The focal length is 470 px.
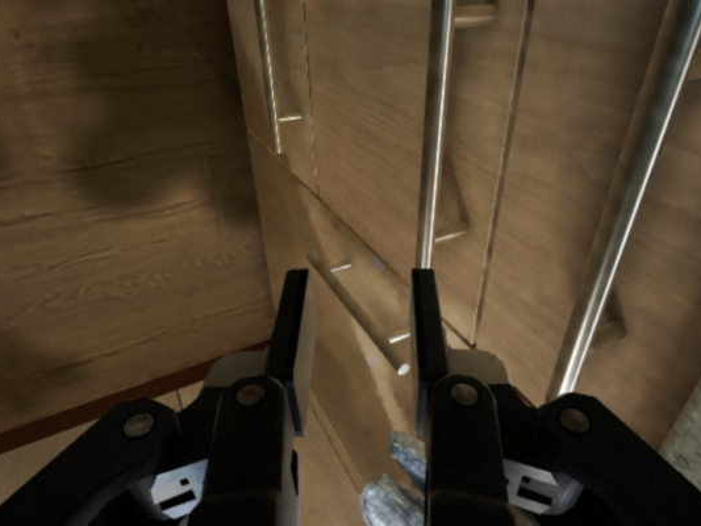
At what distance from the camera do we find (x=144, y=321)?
3.232 feet

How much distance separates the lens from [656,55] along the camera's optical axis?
0.460 ft

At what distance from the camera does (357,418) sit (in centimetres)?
67.1

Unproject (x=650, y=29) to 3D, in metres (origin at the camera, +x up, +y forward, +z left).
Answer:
(0.089, 0.173, -0.115)

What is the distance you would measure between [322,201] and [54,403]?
800mm

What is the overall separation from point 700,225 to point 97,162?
0.85 m

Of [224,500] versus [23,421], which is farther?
[23,421]

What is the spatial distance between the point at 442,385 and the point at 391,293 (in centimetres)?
36.4

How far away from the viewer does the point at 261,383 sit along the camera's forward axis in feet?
0.29

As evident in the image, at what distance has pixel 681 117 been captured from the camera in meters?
0.17

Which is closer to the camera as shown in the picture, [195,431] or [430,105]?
[195,431]

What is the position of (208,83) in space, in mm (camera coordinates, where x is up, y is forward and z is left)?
(308, 813, 243)

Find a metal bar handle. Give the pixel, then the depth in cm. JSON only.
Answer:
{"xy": [271, 71], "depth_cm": 49.3}

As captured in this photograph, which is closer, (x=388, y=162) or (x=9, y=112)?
(x=388, y=162)

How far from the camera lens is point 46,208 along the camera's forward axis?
799mm

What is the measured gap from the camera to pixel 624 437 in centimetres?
7.6

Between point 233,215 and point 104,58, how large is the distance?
341 mm

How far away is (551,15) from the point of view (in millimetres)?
210
